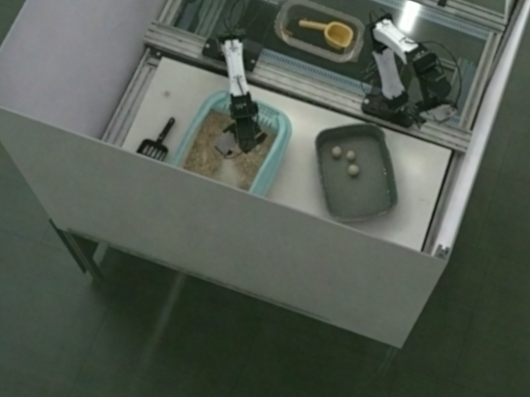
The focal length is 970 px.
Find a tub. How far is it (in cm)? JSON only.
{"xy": [301, 10], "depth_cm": 359.4}
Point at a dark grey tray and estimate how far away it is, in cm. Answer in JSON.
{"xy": [342, 203], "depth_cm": 339.3}
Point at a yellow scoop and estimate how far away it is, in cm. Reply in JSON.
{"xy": [334, 30], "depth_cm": 359.3}
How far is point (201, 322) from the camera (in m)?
3.97
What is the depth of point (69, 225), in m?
3.23
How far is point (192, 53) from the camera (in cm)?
353.5
